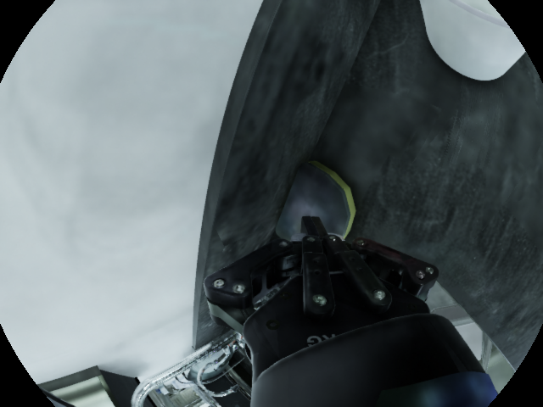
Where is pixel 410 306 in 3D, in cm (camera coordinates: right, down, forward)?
(6.0, 4.5, 6.6)

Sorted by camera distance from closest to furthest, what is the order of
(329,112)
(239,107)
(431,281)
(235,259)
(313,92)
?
(431,281) < (239,107) < (313,92) < (329,112) < (235,259)

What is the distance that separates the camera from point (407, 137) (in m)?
0.131

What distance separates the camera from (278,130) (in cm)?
13.9

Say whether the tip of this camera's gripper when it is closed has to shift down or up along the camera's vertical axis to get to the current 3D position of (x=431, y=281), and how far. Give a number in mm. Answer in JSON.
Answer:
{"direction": "down", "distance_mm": 20}

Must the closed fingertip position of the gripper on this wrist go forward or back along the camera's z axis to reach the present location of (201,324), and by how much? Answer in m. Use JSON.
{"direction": "forward", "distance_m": 0.159}

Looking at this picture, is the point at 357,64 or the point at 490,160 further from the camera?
the point at 357,64

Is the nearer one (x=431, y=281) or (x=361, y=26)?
(x=431, y=281)

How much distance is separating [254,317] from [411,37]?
21.6 cm

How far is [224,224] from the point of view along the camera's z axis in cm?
16.9

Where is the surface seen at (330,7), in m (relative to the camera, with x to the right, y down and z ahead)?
(0.038, -0.126, 0.084)

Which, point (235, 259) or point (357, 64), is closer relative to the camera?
point (357, 64)

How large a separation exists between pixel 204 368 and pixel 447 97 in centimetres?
63.6

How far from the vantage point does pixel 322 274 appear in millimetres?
85

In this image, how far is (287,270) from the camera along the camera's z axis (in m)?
0.122

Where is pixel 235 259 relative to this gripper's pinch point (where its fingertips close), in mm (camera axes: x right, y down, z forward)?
(-74, 48, 66)

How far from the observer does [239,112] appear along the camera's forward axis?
0.107 metres

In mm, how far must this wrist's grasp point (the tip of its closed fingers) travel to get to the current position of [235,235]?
72

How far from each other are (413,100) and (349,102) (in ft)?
0.189

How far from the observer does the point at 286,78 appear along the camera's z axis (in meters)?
0.110

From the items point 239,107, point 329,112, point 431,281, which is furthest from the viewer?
point 329,112

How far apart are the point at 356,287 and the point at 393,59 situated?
17.1 centimetres

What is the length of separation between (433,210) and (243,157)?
0.153 metres

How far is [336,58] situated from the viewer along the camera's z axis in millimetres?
124

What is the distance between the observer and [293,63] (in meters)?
0.104

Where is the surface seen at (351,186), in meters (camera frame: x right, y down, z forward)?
(0.073, -0.016, 0.177)

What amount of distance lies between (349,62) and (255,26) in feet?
0.311
